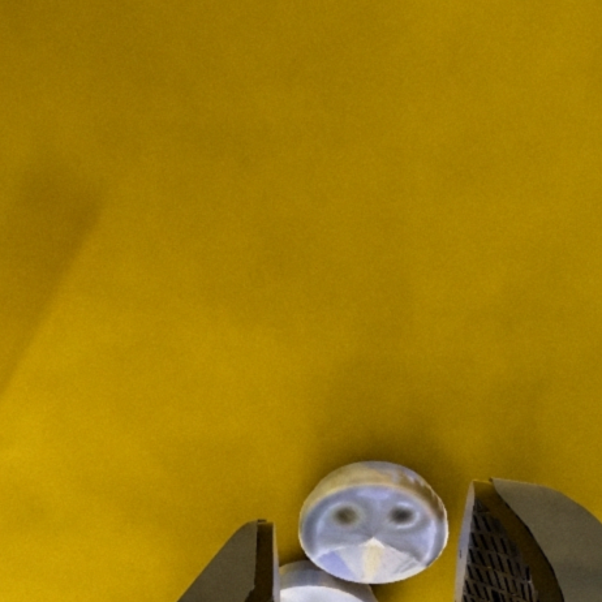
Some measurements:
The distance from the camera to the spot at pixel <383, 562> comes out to 106 millimeters.
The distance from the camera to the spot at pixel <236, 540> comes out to 90 millimeters.
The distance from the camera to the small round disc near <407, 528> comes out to 102 millimeters.
